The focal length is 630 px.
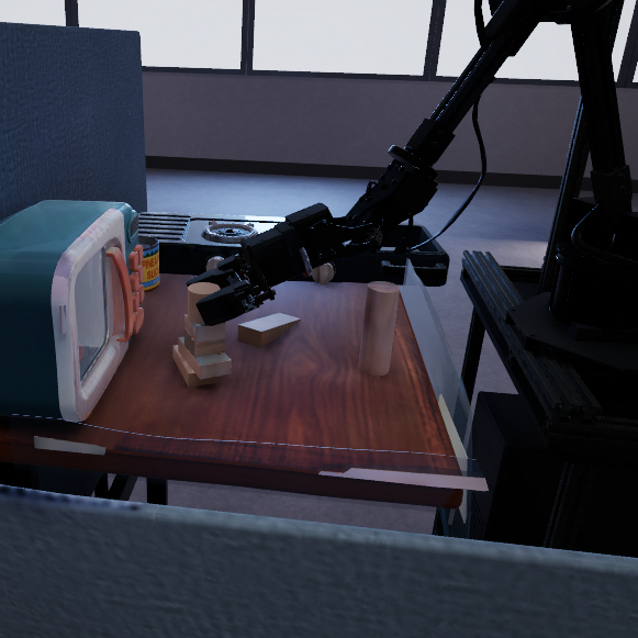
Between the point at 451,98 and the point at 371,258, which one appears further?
the point at 371,258

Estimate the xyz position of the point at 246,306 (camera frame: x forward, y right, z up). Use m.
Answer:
(0.538, -0.064, 0.011)

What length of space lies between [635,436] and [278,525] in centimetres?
46.0

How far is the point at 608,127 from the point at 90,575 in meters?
0.605

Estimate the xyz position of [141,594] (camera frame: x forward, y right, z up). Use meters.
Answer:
(0.297, -0.085, -0.130)

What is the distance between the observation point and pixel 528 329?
0.721 meters

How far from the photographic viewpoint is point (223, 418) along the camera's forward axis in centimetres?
54.0

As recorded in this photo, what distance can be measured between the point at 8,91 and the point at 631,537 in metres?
1.005

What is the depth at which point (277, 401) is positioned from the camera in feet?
1.885

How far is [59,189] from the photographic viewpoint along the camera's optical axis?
0.670m

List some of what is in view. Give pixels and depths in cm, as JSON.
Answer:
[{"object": "tall cylinder", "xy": [387, 306], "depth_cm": 60.6}, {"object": "long wooden wedge block", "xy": [258, 338], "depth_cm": 66.4}]

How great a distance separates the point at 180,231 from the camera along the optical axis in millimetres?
890

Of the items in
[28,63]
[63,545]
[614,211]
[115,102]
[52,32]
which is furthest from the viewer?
[115,102]

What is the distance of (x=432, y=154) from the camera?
577 millimetres

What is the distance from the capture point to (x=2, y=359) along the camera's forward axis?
1.476 feet

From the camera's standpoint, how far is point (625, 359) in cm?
66.9

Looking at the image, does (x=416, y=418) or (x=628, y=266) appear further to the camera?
(x=628, y=266)

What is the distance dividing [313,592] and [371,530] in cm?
4.2
